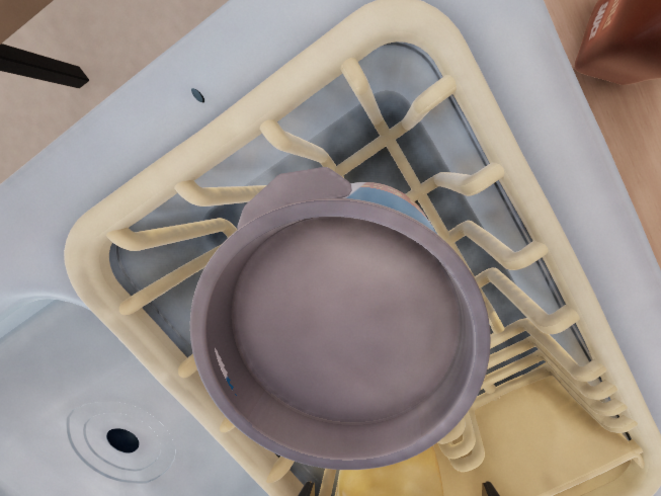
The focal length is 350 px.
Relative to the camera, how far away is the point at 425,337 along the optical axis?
82mm

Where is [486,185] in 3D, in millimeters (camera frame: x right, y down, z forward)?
(43, -17, 88)

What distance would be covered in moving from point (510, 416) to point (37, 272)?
0.18 metres

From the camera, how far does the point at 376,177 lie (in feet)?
0.50

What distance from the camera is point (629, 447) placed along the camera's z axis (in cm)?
10.1

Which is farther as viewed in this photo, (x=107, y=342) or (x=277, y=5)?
(x=107, y=342)

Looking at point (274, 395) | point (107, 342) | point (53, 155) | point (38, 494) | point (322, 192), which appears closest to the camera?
point (322, 192)

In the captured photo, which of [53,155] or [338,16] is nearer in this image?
[338,16]

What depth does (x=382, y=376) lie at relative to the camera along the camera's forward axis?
0.285ft

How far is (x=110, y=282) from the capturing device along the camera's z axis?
120mm

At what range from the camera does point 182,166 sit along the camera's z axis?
0.10m

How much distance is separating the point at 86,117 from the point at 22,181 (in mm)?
29

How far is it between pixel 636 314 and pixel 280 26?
13.7 cm

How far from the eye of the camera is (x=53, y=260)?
127 millimetres

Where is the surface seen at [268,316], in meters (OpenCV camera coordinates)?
(-0.014, 0.017, 0.088)

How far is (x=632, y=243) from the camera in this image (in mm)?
91

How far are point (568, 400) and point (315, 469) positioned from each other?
0.11 meters

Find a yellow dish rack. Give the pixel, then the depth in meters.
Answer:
(522, 428), 0.129 meters
